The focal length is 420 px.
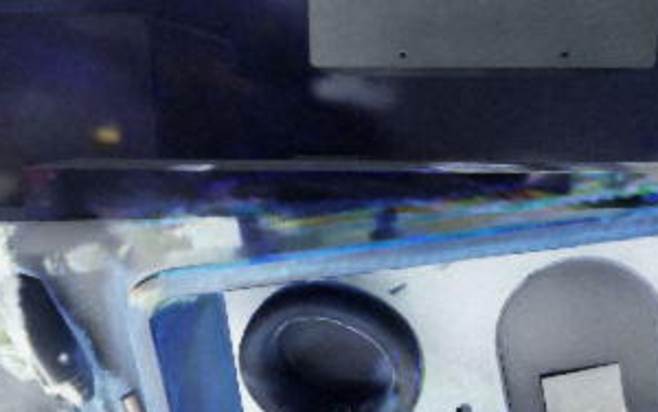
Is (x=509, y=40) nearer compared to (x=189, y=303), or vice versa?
(x=189, y=303)

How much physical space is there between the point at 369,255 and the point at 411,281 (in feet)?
0.16

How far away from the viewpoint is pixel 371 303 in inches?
8.96

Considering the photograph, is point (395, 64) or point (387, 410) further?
point (395, 64)

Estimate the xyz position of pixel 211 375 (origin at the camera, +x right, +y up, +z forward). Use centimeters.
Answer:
(-5.7, -9.5, 27.7)

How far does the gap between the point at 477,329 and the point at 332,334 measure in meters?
0.08

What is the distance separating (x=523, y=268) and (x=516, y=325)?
0.111ft

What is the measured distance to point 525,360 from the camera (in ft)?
0.77

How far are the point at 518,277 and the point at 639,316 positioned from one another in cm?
7.3

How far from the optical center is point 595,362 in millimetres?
223

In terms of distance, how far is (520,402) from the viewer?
0.783 feet

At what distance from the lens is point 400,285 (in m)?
0.24

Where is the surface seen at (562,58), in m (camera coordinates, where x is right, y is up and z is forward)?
(0.368, 0.227, 0.560)

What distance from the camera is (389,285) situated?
0.797 feet

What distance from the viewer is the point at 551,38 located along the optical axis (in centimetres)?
55.6

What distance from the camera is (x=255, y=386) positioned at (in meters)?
0.25

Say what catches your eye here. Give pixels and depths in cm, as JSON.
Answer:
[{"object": "flat grey oval cover", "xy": [551, 340], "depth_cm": 22.6}, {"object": "black ear cushion", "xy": [312, 360], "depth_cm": 26.1}]

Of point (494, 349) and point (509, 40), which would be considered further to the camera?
point (509, 40)
